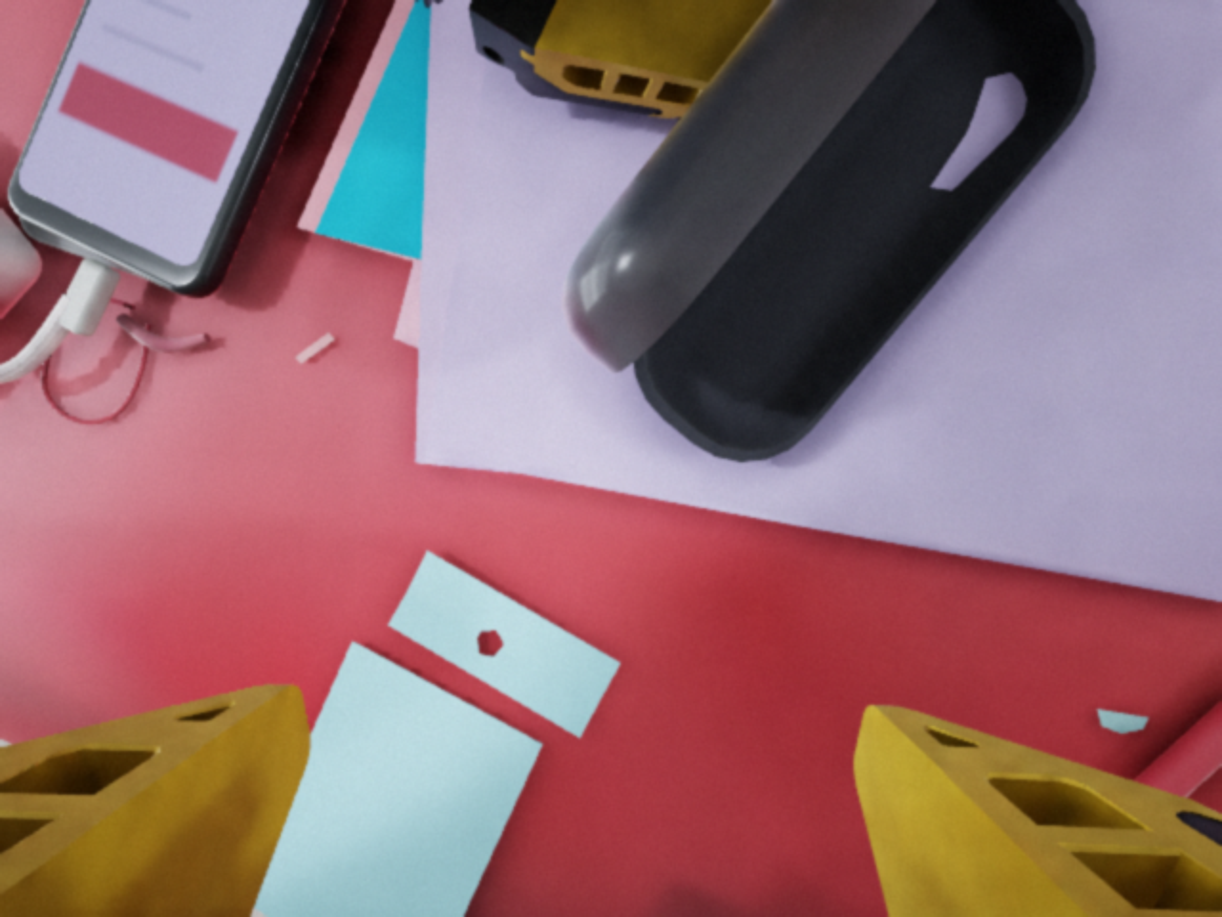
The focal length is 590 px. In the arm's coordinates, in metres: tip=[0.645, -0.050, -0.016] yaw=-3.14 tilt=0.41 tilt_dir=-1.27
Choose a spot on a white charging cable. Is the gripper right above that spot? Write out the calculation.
White charging cable: at (102, 285)
Spot straight below the gripper: (631, 605)
Gap right in the image ≈ -0.159 m
Gap up in the image ≈ 0.086 m
Image right, in the arm's axes = (cos(yaw), sin(yaw)) = (cos(-3.14), sin(-3.14)) = (-1.000, -0.002)
Image up, in the arm's axes = (-sin(yaw), cos(yaw)) = (0.002, -1.000)
Move = gap right × image right + gap up × image up = -0.159 × (-1.000, -0.002) + 0.086 × (0.002, -1.000) = (0.159, -0.086) m
New position = tip + move = (0.645, -0.050) + (0.159, -0.086) = (0.804, -0.136) m
Length of the move = √(0.159² + (-0.086)²) = 0.181 m
Lined up (within 0.02 m)? 0.181 ≥ 0.02, so no
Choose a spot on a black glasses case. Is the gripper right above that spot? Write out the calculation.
Black glasses case: at (781, 163)
Spot straight below the gripper: (631, 605)
Gap right in the image ≈ 0.027 m
Gap up in the image ≈ 0.086 m
Image right, in the arm's axes = (cos(yaw), sin(yaw)) = (cos(-3.14), sin(-3.14)) = (-1.000, -0.002)
Image up, in the arm's axes = (-sin(yaw), cos(yaw)) = (0.002, -1.000)
Move = gap right × image right + gap up × image up = 0.027 × (-1.000, -0.002) + 0.086 × (0.002, -1.000) = (-0.027, -0.086) m
New position = tip + move = (0.645, -0.050) + (-0.027, -0.086) = (0.618, -0.136) m
Length of the move = √((-0.027)² + (-0.086)²) = 0.090 m
Lined up (within 0.02 m)? 0.090 ≥ 0.02, so no
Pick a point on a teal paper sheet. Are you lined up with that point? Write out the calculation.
Teal paper sheet: at (367, 213)
Spot straight below the gripper: (631, 605)
Gap right in the image ≈ -0.081 m
Gap up in the image ≈ 0.110 m
Image right, in the arm's axes = (cos(yaw), sin(yaw)) = (cos(-3.14), sin(-3.14)) = (-1.000, -0.002)
Image up, in the arm's axes = (-sin(yaw), cos(yaw)) = (0.002, -1.000)
Move = gap right × image right + gap up × image up = -0.081 × (-1.000, -0.002) + 0.110 × (0.002, -1.000) = (0.081, -0.110) m
New position = tip + move = (0.645, -0.050) + (0.081, -0.110) = (0.726, -0.160) m
Length of the move = √(0.081² + (-0.110)²) = 0.137 m
Lined up (within 0.02 m)? 0.137 ≥ 0.02, so no
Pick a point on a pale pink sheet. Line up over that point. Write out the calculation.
Pale pink sheet: at (319, 195)
Spot straight below the gripper: (631, 605)
Gap right in the image ≈ -0.095 m
Gap up in the image ≈ 0.114 m
Image right, in the arm's axes = (cos(yaw), sin(yaw)) = (cos(-3.14), sin(-3.14)) = (-1.000, -0.002)
Image up, in the arm's axes = (-sin(yaw), cos(yaw)) = (0.002, -1.000)
Move = gap right × image right + gap up × image up = -0.095 × (-1.000, -0.002) + 0.114 × (0.002, -1.000) = (0.095, -0.114) m
New position = tip + move = (0.645, -0.050) + (0.095, -0.114) = (0.740, -0.164) m
Length of the move = √(0.095² + (-0.114)²) = 0.148 m
Lined up before moving (within 0.02 m)? 0.148 ≥ 0.02, so no
